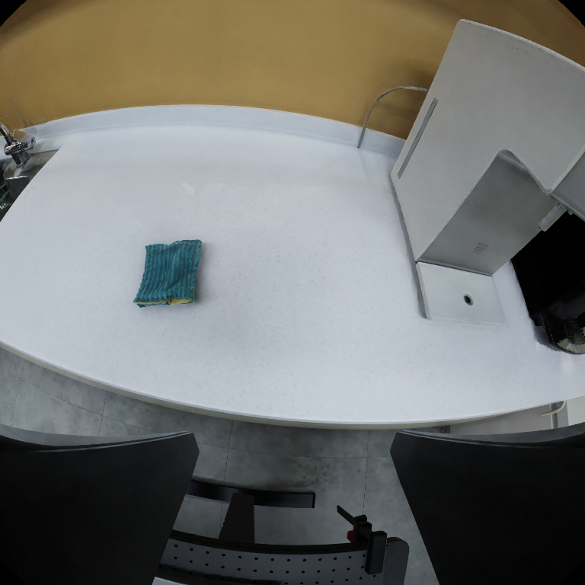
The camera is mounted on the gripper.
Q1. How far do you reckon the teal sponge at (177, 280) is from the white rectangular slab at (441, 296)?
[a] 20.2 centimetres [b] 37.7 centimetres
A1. [b]

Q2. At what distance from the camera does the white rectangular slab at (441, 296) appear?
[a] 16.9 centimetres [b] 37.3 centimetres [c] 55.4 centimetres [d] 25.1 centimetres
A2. [b]

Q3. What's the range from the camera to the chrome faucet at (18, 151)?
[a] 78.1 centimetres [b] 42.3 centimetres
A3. [b]

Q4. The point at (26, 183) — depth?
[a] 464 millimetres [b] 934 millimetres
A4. [a]

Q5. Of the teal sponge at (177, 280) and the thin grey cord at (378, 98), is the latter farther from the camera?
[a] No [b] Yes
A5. [b]

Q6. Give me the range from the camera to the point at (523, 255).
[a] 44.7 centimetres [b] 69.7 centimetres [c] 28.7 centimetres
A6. [a]

